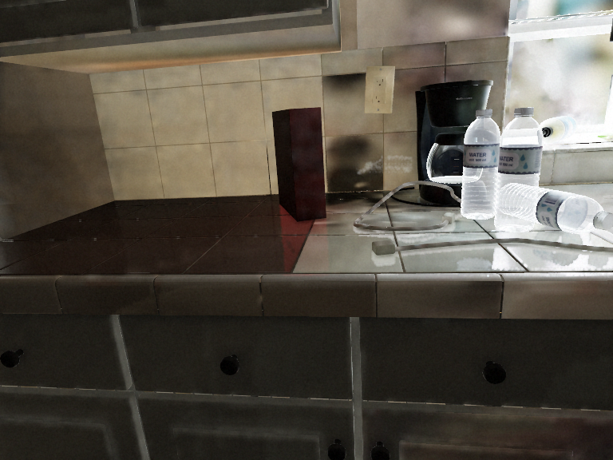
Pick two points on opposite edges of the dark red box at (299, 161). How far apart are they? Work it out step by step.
Actual size ≈ 22.1 cm
Opposite edges: (296, 108), (303, 221)
Size in pixels = √((303 - 296)² + (221 - 108)²) = 113 px
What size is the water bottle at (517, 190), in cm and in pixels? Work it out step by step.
Actual size ≈ 18.6 cm
Opposite edges: (514, 232), (523, 115)
Size in pixels = √((523 - 514)² + (232 - 115)²) = 117 px
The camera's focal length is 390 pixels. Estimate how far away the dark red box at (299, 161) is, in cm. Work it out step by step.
Distance = focal length × actual size / size in pixels = 390 × 22.1 / 113 = 76.3 cm
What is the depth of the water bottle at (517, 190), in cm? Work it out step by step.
Distance = focal length × actual size / size in pixels = 390 × 18.6 / 117 = 62.0 cm
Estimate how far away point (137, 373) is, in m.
0.612
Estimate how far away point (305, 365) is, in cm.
56.7
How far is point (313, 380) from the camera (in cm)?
57.2
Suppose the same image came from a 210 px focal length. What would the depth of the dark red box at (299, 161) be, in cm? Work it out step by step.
Distance = focal length × actual size / size in pixels = 210 × 22.1 / 113 = 41.1 cm
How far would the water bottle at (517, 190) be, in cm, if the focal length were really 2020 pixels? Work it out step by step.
Distance = focal length × actual size / size in pixels = 2020 × 18.6 / 117 = 321.1 cm
